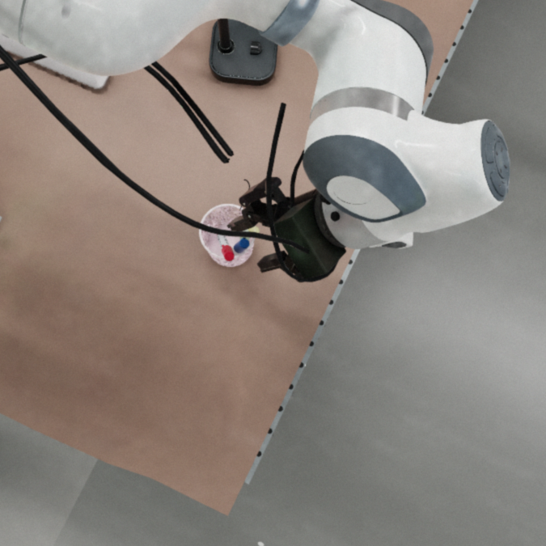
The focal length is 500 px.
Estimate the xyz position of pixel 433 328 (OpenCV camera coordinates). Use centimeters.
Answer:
(50.8, 17.7, 159.0)

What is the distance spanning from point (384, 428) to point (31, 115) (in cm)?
125.3

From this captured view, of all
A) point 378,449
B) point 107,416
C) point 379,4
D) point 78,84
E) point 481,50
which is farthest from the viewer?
point 481,50

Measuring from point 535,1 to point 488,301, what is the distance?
111.5cm

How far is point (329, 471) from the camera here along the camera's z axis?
1509mm

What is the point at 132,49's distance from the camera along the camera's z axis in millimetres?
328

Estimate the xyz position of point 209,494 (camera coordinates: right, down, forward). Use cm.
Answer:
(-10.1, 35.5, 80.8)

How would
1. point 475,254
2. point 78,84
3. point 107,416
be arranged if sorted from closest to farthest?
1. point 107,416
2. point 78,84
3. point 475,254

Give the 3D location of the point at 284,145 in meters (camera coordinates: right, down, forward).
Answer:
(0.021, -0.231, 0.909)

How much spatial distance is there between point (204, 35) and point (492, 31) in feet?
4.256

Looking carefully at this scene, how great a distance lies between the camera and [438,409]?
5.087 feet

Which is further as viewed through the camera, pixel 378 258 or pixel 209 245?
pixel 378 258

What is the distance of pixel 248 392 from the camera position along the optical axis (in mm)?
836

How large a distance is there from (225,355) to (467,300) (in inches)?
40.94

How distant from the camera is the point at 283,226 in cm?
54.2

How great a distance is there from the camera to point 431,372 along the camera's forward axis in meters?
1.568

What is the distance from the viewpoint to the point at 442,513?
150.2 cm

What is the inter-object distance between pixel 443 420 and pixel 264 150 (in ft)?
3.528

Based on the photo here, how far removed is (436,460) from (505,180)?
1.313 m

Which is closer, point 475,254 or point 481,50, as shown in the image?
point 475,254

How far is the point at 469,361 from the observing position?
1578mm

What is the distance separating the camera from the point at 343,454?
4.983ft

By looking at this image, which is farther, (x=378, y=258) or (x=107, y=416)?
(x=378, y=258)
